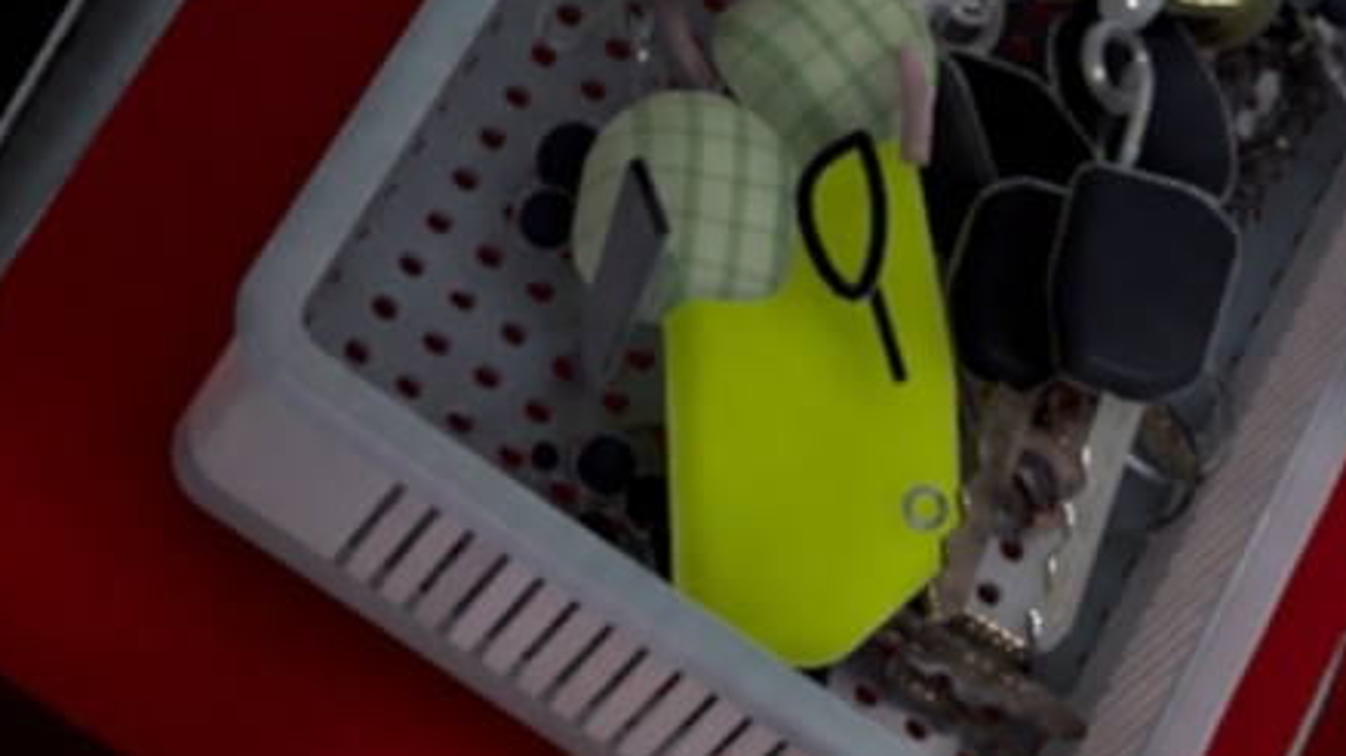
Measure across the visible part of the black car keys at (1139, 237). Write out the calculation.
Actual size ≈ 3.9 cm
Edges: (989, 187), (1235, 269)
Size in the image = √((1235 - 989)² + (269 - 187)²) = 259 px
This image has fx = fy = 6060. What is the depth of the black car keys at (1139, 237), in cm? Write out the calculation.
Depth = focal length × actual size / size in the image = 6060 × 3.9 / 259 = 91.3 cm
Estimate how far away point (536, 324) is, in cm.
91.3
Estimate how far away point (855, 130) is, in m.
0.894
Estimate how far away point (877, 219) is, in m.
0.891
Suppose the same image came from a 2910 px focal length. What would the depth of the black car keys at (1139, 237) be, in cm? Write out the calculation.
Depth = focal length × actual size / size in the image = 2910 × 3.9 / 259 = 43.8 cm
